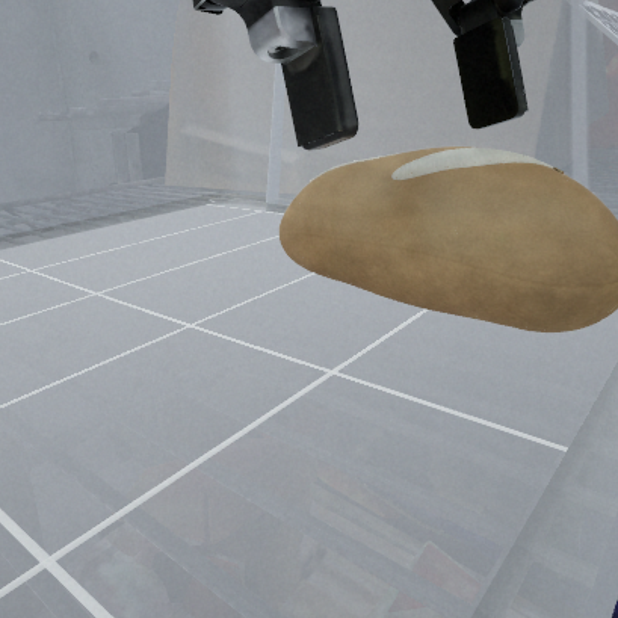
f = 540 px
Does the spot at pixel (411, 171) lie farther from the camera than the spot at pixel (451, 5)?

no

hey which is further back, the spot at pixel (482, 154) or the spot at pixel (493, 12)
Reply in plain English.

That would be the spot at pixel (493, 12).

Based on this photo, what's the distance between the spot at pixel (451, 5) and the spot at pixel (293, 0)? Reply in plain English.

roughly 91mm

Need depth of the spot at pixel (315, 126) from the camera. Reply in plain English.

Roughly 161mm from the viewpoint.

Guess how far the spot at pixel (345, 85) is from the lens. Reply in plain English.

154mm or so.

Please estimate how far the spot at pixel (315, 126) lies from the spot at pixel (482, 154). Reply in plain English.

It's about 53mm.

